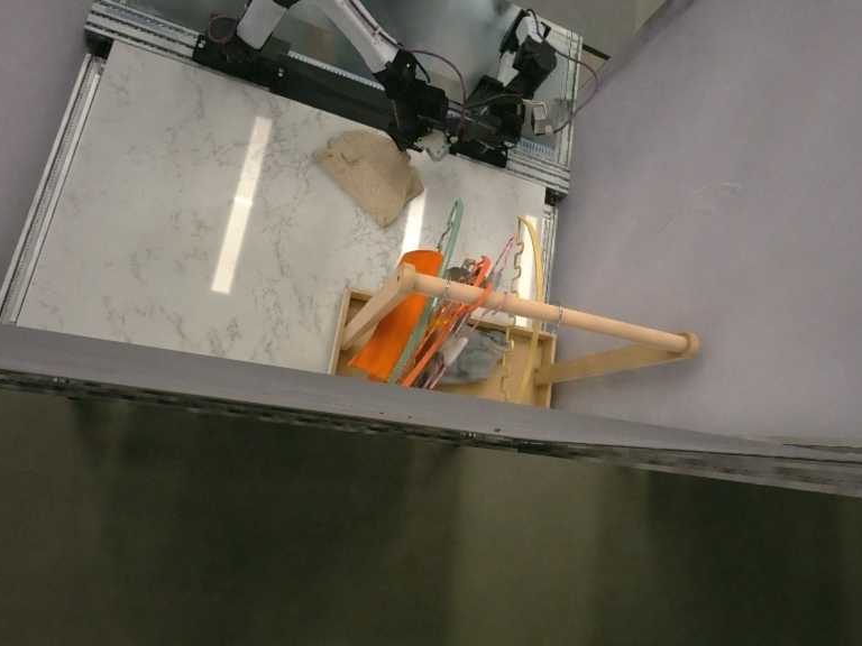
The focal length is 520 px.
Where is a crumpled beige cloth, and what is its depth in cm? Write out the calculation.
Pixel: (384, 167)
Edges: (340, 135), (408, 203)
Apparent size = sqrt((408 - 340)**2 + (203 - 135)**2) = 96 px
True size ~ 23.5 cm
Depth = focal length * true size / apparent size = 520 * 23.5 / 96 = 127.3 cm
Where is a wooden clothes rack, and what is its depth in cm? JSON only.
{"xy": [653, 344], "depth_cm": 90.3}
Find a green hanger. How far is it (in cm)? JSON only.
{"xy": [459, 205], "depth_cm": 91.3}
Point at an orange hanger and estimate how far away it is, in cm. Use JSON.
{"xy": [487, 288], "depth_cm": 77.4}
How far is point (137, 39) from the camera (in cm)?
117.9
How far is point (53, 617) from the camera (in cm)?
151.4
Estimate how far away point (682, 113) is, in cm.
115.5
